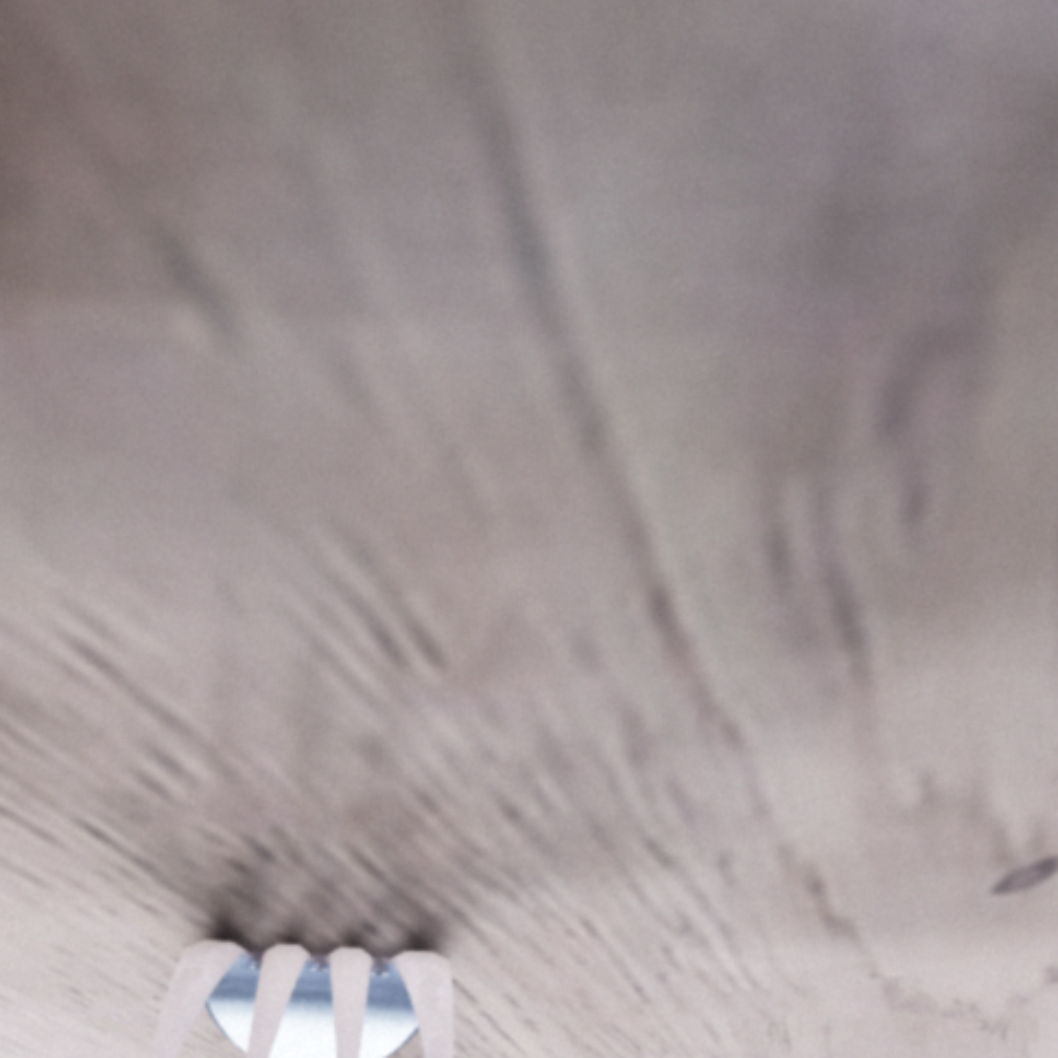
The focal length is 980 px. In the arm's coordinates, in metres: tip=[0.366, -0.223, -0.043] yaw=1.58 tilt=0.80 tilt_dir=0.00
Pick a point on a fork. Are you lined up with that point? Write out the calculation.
Fork: at (294, 995)
Spot straight below the gripper: (332, 895)
Offset right in the picture ≈ -0.003 m
Offset up in the picture ≈ -0.020 m
Picture right, in the arm's axes = (cos(yaw), sin(yaw)) = (cos(1.58), sin(1.58)) = (-0.009, 1.000)
Picture up, in the arm's axes = (-sin(yaw), cos(yaw)) = (-1.000, -0.009)
Move = offset right × picture right + offset up × picture up = -0.003 × (-0.009, 1.000) + (-0.020) × (-1.000, -0.009) = (0.020, -0.003) m
Goal = tip + move = (0.366, -0.223) + (0.020, -0.003) = (0.386, -0.226) m
Distance to move = √(0.020² + (-0.003)²) = 0.02022 m
Lined up (within 0.02 m)? 0.02022 ≥ 0.02, so no
